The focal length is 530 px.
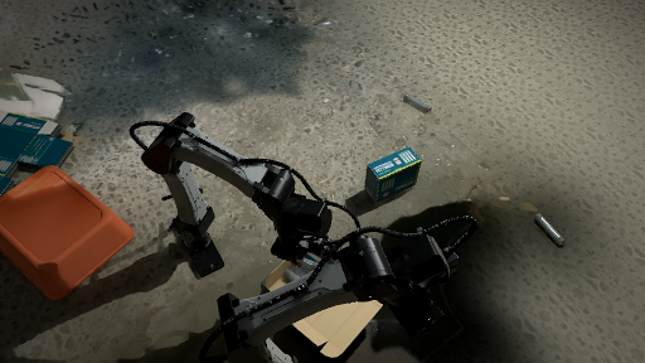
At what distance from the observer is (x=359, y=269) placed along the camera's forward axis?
77.5 centimetres

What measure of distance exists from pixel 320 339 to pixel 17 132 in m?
1.126

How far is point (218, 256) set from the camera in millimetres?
1381

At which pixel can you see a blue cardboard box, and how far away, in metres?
(403,177), 1.475 metres

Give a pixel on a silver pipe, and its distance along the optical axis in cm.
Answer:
(537, 217), 146.5 cm

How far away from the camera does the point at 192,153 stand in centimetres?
104.0

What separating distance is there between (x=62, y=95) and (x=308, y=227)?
1.102 metres

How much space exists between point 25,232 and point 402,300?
96.9cm

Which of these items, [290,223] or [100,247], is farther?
[100,247]

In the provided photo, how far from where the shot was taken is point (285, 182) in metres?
1.062

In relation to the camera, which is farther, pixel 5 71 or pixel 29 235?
pixel 5 71

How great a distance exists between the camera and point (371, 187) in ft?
4.880

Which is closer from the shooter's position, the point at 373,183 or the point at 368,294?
the point at 368,294

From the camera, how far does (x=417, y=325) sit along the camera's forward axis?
0.913 m

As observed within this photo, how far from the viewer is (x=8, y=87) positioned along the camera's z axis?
1760 millimetres

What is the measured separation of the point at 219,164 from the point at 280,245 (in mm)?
245

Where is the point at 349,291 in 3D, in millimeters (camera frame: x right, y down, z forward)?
(39, 159, 769)

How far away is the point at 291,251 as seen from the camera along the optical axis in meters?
1.160

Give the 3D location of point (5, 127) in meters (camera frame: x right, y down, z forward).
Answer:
(-0.963, -0.163, 1.622)
